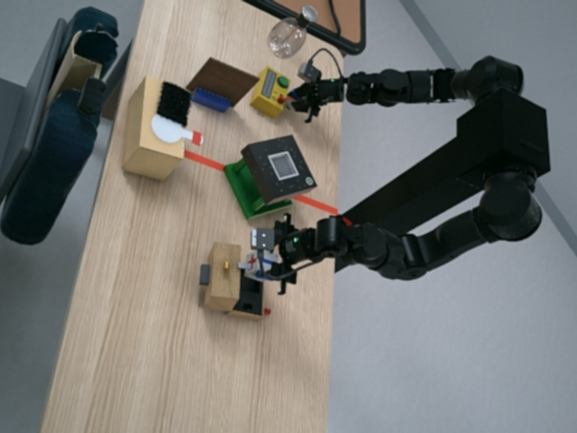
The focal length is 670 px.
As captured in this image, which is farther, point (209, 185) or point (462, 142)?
point (209, 185)

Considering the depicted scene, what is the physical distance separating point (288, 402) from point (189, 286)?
1.016 ft

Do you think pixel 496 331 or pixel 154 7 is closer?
pixel 154 7

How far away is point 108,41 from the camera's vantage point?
126.5cm

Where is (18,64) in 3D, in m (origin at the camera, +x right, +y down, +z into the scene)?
(-0.882, -0.496, 2.203)

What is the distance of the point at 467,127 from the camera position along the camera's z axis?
1.359 meters

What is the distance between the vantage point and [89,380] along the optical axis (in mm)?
1166

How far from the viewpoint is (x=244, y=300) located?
136.9 cm

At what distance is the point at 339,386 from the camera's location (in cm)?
240.8

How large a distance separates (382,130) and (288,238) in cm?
194.8

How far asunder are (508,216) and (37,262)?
4.529ft

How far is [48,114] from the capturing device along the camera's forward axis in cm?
123.3

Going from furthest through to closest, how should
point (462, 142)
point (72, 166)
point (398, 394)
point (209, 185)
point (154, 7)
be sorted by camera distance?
point (398, 394) → point (154, 7) → point (209, 185) → point (462, 142) → point (72, 166)

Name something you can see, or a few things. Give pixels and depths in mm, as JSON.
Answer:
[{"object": "stand", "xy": [260, 181], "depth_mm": 1415}, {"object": "white round paddle", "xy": [169, 129], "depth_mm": 1340}, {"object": "case", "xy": [231, 277], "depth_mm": 1291}, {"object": "black fur cloth", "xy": [170, 99], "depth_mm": 1359}, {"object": "dark brown panel", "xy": [230, 89], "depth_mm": 1526}, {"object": "tan cardboard electroscope box", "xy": [138, 140], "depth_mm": 1303}]

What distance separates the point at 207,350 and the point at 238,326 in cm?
8.9

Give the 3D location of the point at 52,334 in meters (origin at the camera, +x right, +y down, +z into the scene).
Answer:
(-0.674, 0.337, 1.928)

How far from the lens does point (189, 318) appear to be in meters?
1.317

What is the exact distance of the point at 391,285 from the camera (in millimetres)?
2748
